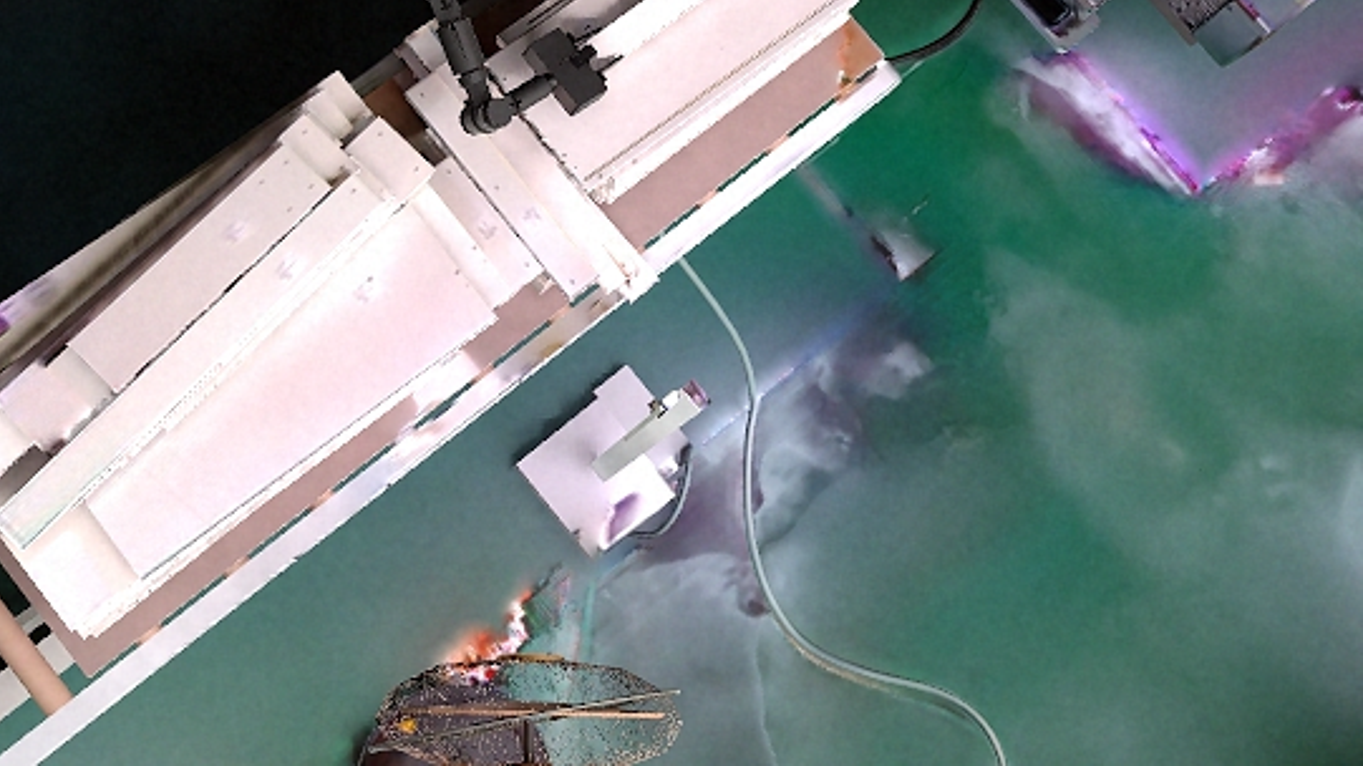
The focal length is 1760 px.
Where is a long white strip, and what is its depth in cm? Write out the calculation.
Position in the image: (205, 354)
Edge pixels: (5, 536), (368, 186)
Apparent span = sqrt((368 - 5)^2 + (536 - 186)^2) = 504 px
Physical span: about 87.5 cm
Depth = focal length * physical span / apparent span = 1760 * 87.5 / 504 = 305.6 cm
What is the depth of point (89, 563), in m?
3.081
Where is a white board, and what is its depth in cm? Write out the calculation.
Position in the image: (495, 180)
Edge pixels: (418, 81), (584, 289)
Apparent span = sqrt((584 - 418)^2 + (289 - 81)^2) = 266 px
Physical span: about 53.6 cm
Depth = focal length * physical span / apparent span = 1760 * 53.6 / 266 = 354.6 cm
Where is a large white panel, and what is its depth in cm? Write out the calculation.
Position in the image: (394, 328)
Edge pixels: (100, 525), (453, 261)
Apparent span = sqrt((453 - 100)^2 + (525 - 261)^2) = 441 px
Physical span: about 78.7 cm
Depth = focal length * physical span / apparent span = 1760 * 78.7 / 441 = 314.1 cm
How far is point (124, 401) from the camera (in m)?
3.068
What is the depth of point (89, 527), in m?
3.095
